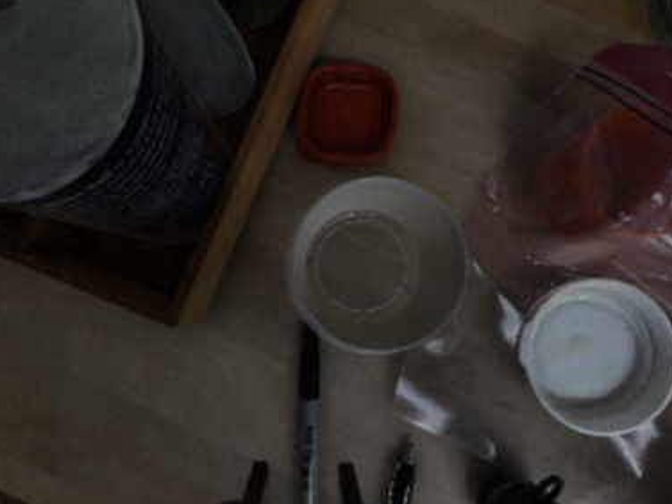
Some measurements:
Depth-wise, which is further back, the dark blue salt canister at (161, 195) or the red lid at (352, 117)? Return JSON. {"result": "red lid"}
What's the straight distance from the red lid at (352, 117) over to the dark blue salt canister at (161, 195) (inches)? Return JSON. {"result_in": 5.9}
Find the distance between the white round container at (604, 333) and the camera. Measure in inches. Return JSON. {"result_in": 10.0}
So how far away from us is the grey marker at (311, 460) in this picture (inches)? Return JSON. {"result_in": 9.0}
Please tell me the depth of the translucent round container at (349, 272) as seen from the camera. Measure in inches. Return JSON. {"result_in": 9.7}
What distance separates the spot at (179, 469) from the camera (inches)? Return JSON. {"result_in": 9.1}
Compute the depth of the spot at (313, 378) in camera coordinates. Measure in inches. Return JSON. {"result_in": 9.1}
I'd like to know the distance between the white round container at (604, 333) and the spot at (179, 469). Measure in inches. Return JSON. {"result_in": 11.7}
